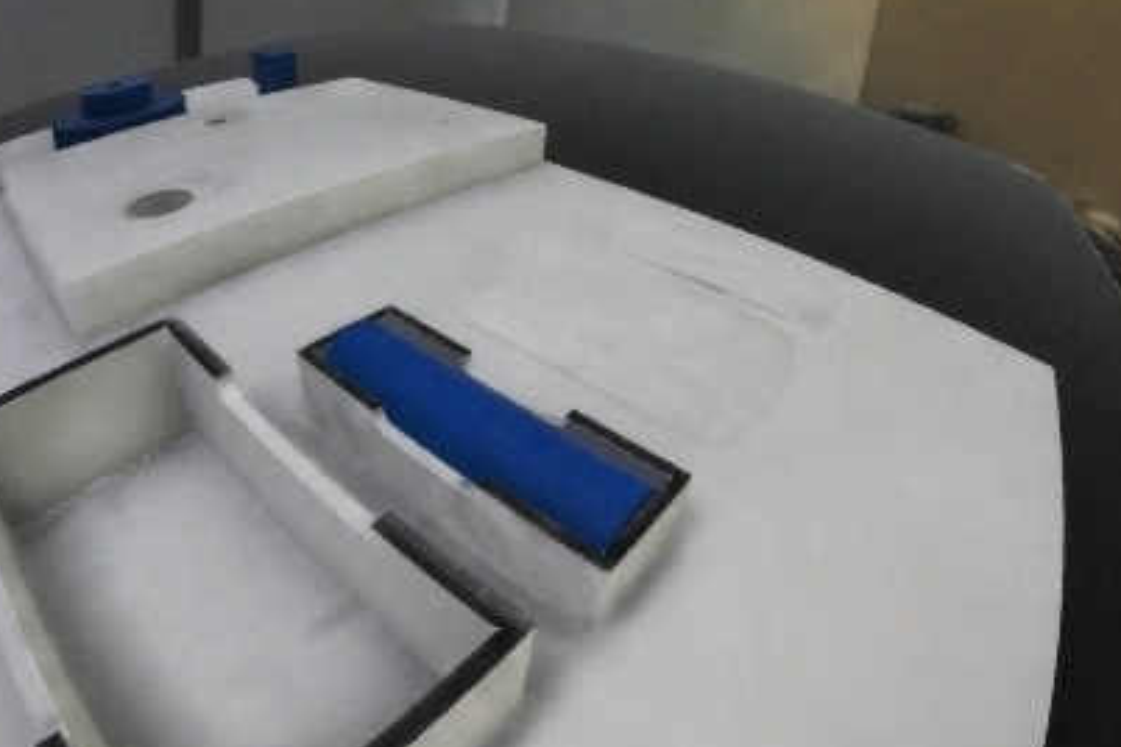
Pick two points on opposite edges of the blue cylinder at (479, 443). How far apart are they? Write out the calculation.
Real size ≈ 1.2 cm
Opposite edges: (460, 476), (506, 398)
Size in the image = √((506 - 460)² + (476 - 398)²) = 91 px
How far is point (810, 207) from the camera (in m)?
0.214
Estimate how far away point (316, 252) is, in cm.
14.2
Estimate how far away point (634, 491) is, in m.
0.068
